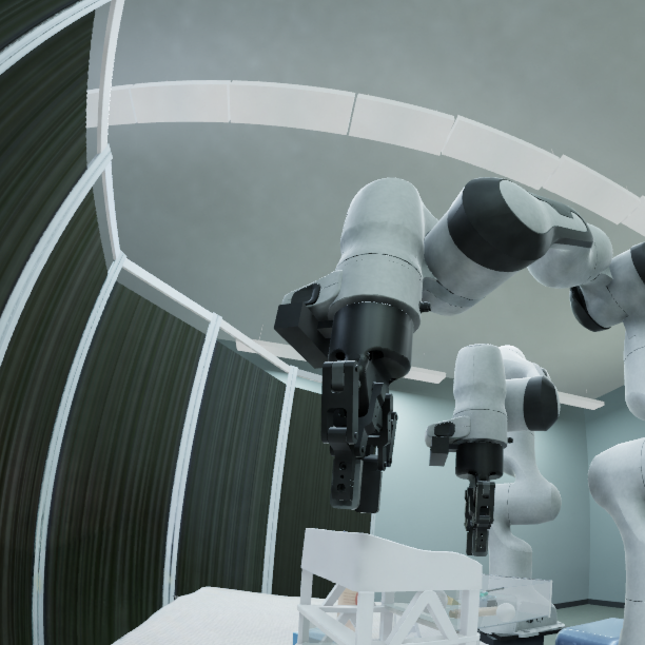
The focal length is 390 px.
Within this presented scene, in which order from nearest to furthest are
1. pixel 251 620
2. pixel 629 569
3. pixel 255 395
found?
1. pixel 629 569
2. pixel 251 620
3. pixel 255 395

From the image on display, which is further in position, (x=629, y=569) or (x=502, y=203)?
(x=629, y=569)

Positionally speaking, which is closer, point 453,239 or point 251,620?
point 453,239

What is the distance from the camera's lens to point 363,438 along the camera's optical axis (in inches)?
10.98

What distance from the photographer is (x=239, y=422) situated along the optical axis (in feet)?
5.661

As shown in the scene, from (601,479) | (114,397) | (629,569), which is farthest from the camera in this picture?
(114,397)

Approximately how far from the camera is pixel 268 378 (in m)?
1.957

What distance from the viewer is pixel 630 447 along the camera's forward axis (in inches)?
16.47

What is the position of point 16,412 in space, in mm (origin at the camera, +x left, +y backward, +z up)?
(796, -782, -171)

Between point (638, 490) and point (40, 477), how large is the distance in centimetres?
145.9

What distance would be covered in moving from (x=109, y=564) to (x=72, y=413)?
52.1 cm

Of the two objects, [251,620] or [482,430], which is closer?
[482,430]

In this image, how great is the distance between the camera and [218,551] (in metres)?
1.414

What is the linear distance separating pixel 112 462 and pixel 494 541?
48.71 inches

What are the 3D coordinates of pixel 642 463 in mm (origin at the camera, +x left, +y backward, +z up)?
(-434, -379, -174)

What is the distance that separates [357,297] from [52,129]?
0.794 meters

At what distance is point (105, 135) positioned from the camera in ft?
3.004

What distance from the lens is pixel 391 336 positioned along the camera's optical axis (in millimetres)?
320

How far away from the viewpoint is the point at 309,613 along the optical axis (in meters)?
0.387

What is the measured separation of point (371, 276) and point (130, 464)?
50.32 inches

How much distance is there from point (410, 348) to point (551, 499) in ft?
2.322

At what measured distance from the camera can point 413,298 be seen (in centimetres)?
34.3

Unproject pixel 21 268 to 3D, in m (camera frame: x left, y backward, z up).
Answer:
(0.694, -0.726, 0.163)
